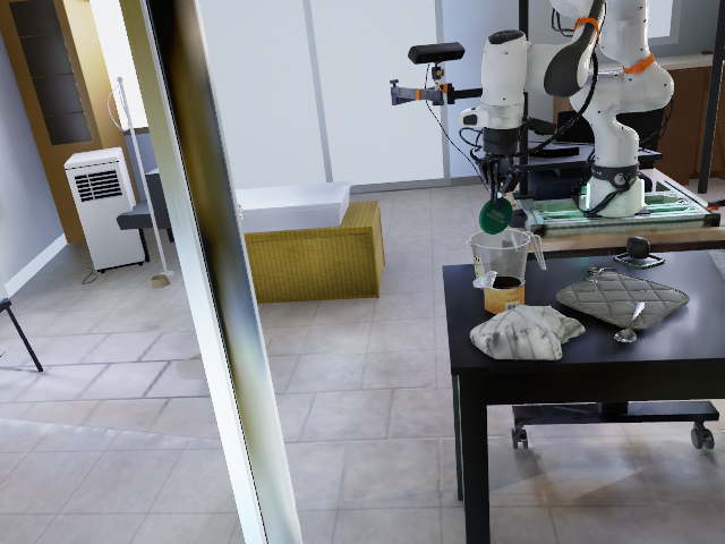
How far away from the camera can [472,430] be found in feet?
3.674

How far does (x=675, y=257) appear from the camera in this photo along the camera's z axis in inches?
55.36

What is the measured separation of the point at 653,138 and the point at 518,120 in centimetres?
124.5

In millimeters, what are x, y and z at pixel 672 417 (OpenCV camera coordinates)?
(975, 458, 1819)

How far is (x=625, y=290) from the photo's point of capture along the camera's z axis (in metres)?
1.231

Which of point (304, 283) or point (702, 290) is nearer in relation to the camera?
point (702, 290)

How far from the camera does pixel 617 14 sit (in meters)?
1.422

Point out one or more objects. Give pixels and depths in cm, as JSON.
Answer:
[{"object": "white checked cloth", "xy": [547, 326], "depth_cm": 108.1}, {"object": "grey pot holder", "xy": [612, 303], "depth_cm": 118.0}, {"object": "green lid", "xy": [492, 226], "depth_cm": 130.9}, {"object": "opened can", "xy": [494, 302], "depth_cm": 121.9}]

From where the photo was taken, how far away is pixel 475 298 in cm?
131.4

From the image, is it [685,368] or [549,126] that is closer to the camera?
[685,368]

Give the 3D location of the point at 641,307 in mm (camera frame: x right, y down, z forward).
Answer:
(554, 71, 1147)

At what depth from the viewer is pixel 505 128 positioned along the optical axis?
117.1 centimetres

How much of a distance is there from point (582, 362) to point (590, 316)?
180 mm

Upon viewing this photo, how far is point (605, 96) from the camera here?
1.536m

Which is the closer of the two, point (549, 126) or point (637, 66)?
point (549, 126)

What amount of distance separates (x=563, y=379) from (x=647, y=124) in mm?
1447

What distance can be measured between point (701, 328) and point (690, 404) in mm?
918

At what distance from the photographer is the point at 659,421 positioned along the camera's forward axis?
1.828 metres
